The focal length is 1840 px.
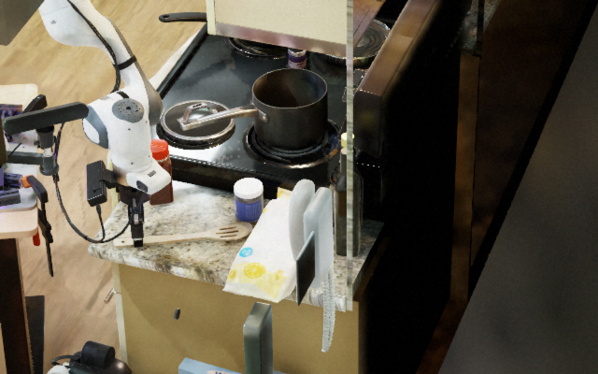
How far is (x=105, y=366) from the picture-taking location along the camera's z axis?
4278mm

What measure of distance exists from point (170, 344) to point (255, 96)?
610mm

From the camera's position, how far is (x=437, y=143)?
4.673 metres

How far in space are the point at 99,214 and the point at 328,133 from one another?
69.8cm

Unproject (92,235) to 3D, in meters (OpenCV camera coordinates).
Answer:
(-0.620, 0.144, 5.516)

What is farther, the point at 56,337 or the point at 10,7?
the point at 56,337

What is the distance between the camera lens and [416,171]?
4498 millimetres

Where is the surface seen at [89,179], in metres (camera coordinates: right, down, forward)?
(-0.455, -0.015, 3.988)

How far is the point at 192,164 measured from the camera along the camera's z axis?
13.921ft

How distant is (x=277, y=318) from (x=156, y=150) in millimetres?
465

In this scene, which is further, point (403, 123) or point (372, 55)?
point (372, 55)

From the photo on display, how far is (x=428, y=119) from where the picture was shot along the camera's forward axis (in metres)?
4.517

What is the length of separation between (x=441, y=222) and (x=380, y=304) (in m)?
0.756

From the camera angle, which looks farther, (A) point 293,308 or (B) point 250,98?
(B) point 250,98

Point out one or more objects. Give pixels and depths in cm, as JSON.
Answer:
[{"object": "wooden spoon", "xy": [225, 234], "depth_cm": 411.4}, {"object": "stove burner coil", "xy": [290, 151], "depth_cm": 426.3}, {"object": "dark grey pot", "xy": [286, 96], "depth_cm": 438.5}]

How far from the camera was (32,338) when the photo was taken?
16.428 ft

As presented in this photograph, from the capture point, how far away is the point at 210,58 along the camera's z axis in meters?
4.616

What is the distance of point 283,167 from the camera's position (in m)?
4.229
